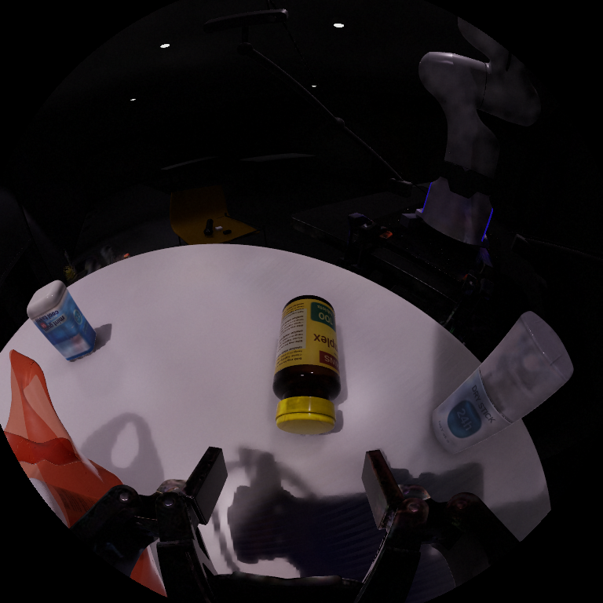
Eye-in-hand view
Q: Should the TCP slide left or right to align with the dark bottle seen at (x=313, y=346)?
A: Right
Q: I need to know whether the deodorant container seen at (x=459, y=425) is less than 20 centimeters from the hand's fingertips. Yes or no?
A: Yes
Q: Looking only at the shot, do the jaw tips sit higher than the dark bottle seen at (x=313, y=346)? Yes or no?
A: No
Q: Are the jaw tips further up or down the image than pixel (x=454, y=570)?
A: Up
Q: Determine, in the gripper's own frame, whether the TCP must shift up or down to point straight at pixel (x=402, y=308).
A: Up
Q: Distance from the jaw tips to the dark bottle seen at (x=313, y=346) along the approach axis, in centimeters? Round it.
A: About 5 centimeters
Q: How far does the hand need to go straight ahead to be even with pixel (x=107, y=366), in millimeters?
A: About 80 millimeters
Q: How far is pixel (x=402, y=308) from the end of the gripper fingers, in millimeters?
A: About 212 millimeters
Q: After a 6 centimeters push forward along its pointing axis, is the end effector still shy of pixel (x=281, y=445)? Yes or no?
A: No
